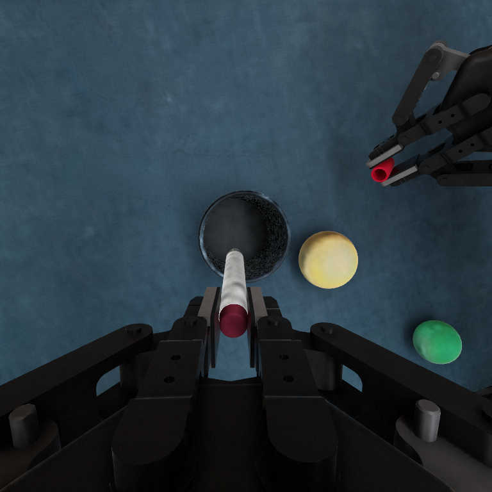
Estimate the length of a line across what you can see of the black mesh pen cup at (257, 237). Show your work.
Physical size ≈ 8.2 cm
Edges: (199, 227), (290, 244)
Apparent size = √((290 - 199)² + (244 - 227)²) = 93 px
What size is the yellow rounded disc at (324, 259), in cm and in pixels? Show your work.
Physical size ≈ 6.4 cm
Edges: (298, 259), (358, 259)
Apparent size = 358 - 298 = 60 px
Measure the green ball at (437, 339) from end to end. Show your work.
Physical size ≈ 5.2 cm
Edges: (437, 320), (437, 363)
Apparent size = 363 - 320 = 43 px
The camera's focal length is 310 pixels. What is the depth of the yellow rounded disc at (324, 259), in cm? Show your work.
Distance = focal length × physical size / apparent size = 310 × 6.4 / 60 = 33.1 cm
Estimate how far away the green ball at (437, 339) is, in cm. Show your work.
Distance = focal length × physical size / apparent size = 310 × 5.2 / 43 = 37.5 cm
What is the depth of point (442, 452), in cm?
6.7
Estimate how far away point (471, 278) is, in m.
0.419
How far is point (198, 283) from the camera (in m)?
0.371
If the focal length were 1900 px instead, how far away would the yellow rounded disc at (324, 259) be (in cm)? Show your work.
Distance = focal length × physical size / apparent size = 1900 × 6.4 / 60 = 202.7 cm
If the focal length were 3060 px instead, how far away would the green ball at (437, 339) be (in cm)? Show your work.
Distance = focal length × physical size / apparent size = 3060 × 5.2 / 43 = 370.0 cm
